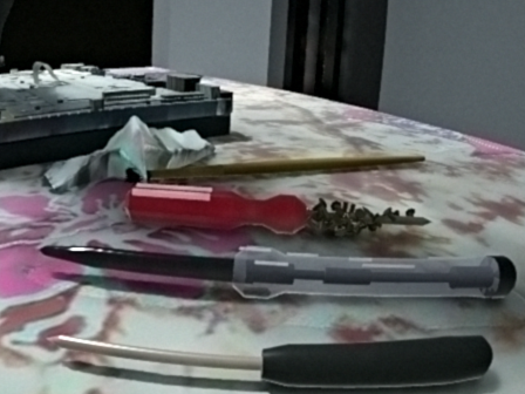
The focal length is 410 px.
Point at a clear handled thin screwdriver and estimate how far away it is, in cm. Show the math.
Pixel: (389, 278)
Opposite edges: (275, 295), (277, 250)
Span in pixels = sqrt((277 - 275)^2 + (295 - 250)^2) = 45 px
True span: about 1.1 cm
Depth = focal length * true span / span in pixels = 410 * 1.1 / 45 = 10.0 cm
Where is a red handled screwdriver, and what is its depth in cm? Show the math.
Pixel: (233, 211)
Opposite edges: (125, 200), (424, 225)
Span in pixels = sqrt((424 - 125)^2 + (225 - 200)^2) = 300 px
True span: about 10.3 cm
Depth = focal length * true span / span in pixels = 410 * 10.3 / 300 = 14.1 cm
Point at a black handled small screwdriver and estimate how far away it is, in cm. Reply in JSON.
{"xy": [319, 369], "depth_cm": 6.9}
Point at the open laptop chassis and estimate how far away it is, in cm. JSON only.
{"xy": [81, 109], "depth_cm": 20.6}
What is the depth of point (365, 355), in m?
0.070
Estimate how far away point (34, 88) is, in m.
0.284
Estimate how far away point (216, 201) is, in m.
0.134
